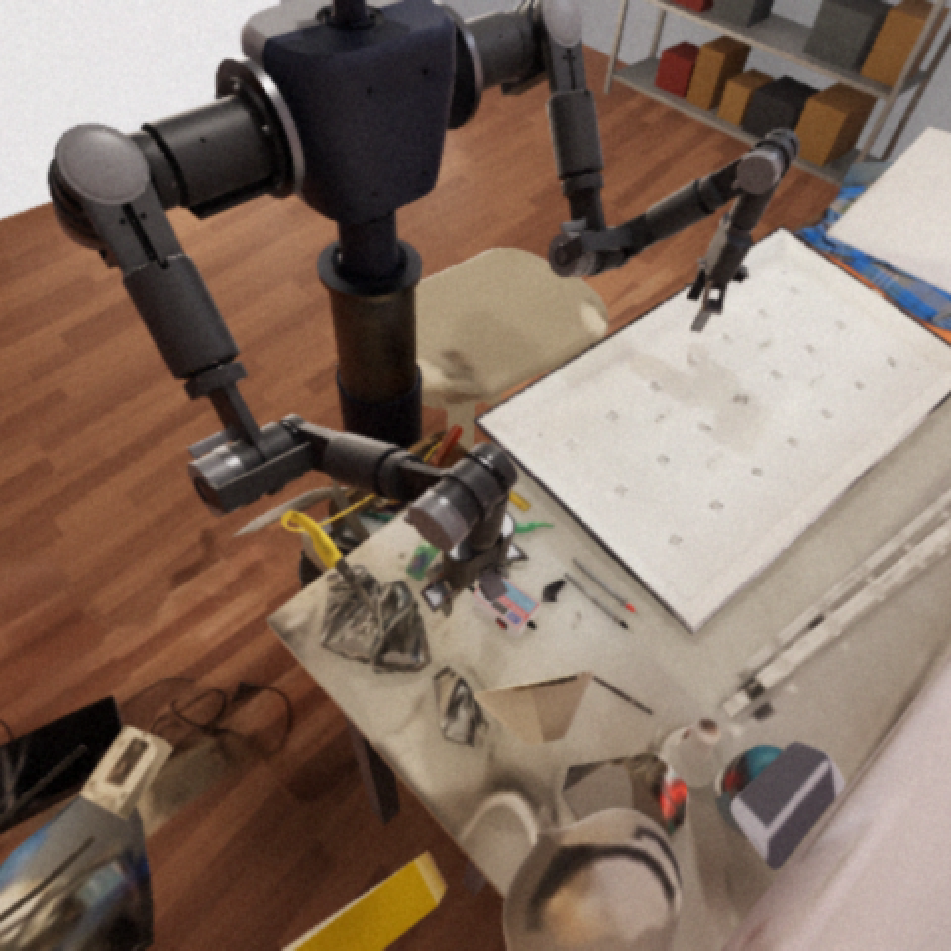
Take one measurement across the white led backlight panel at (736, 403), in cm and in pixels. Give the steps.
Physical span ~ 52.8 cm
Edge pixels: (649, 309), (831, 505)
Span in the image = sqrt((831 - 649)**2 + (505 - 309)**2) = 267 px
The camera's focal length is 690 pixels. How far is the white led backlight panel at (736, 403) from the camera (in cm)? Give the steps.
Depth = focal length * physical span / span in the image = 690 * 52.8 / 267 = 136.4 cm
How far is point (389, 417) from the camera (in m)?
1.44
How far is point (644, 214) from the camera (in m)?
1.19
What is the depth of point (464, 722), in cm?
93.1
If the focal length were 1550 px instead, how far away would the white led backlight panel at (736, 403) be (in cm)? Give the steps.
Depth = focal length * physical span / span in the image = 1550 * 52.8 / 267 = 306.5 cm
